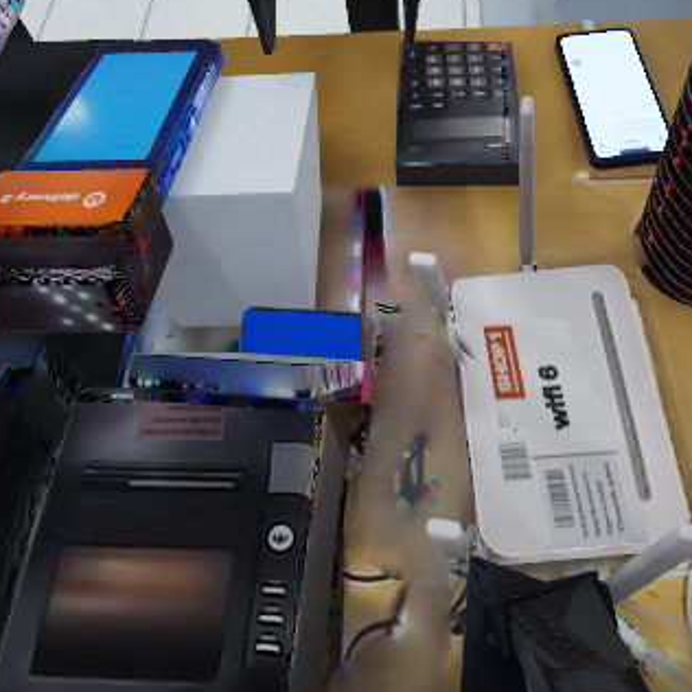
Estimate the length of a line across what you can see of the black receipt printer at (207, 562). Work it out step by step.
Actual span ≈ 15.7 cm
Endpoints: (30, 547), (332, 574)
Span in the image = √((332 - 30)² + (574 - 547)²) = 303 px
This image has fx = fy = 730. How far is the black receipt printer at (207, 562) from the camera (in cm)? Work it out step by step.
Distance = focal length × actual span / span in the image = 730 × 15.7 / 303 = 37.8 cm
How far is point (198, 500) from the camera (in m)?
0.369
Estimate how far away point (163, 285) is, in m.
0.491
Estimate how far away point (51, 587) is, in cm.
35.2
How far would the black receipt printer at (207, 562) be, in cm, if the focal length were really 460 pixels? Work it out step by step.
Distance = focal length × actual span / span in the image = 460 × 15.7 / 303 = 23.8 cm
